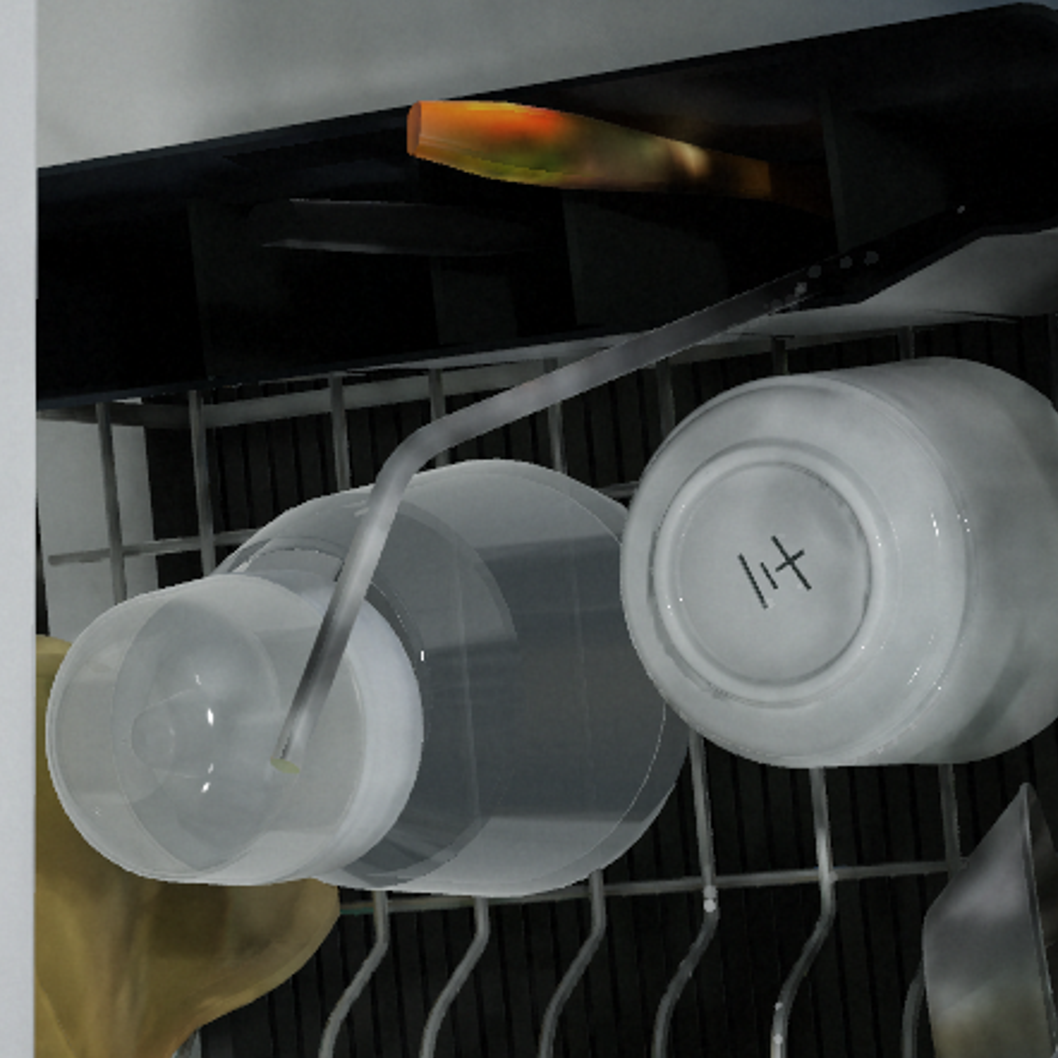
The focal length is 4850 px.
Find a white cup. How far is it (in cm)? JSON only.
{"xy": [850, 499], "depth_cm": 94.7}
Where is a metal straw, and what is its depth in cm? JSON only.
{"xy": [377, 506], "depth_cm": 87.3}
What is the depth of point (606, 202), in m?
0.977
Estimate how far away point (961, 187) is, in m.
0.996
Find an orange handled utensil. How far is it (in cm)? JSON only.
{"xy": [513, 144], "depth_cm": 94.1}
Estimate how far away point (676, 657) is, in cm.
97.1
